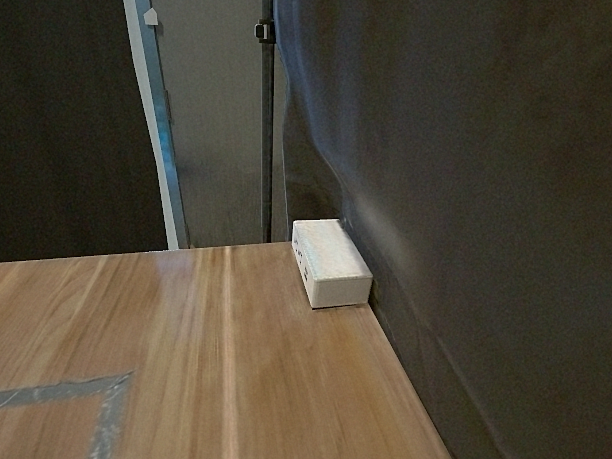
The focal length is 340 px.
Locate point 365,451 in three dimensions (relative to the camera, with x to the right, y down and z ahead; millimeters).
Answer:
(48, 178, 271)

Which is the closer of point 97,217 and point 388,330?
point 388,330

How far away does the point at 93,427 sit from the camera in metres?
0.276

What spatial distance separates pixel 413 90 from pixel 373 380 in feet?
0.852

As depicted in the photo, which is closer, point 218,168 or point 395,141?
point 395,141

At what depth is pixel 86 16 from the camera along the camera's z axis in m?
1.215

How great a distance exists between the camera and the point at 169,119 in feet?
4.866

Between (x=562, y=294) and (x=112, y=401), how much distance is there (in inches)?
13.50

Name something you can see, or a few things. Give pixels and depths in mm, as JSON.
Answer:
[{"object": "white rectangular box", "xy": [313, 248], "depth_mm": 434}]

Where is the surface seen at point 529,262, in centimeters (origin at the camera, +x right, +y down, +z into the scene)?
(11.3, 1.7, 17.2)

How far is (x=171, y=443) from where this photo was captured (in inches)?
10.57

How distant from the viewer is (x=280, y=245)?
523 mm

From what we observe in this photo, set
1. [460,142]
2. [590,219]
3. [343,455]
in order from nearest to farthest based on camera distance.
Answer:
[590,219] < [460,142] < [343,455]

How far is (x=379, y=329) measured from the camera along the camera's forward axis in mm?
384

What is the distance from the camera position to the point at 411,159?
0.862 ft

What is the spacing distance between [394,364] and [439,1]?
1.010 ft

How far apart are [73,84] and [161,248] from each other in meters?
0.814

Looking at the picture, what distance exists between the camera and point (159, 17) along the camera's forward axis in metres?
1.312
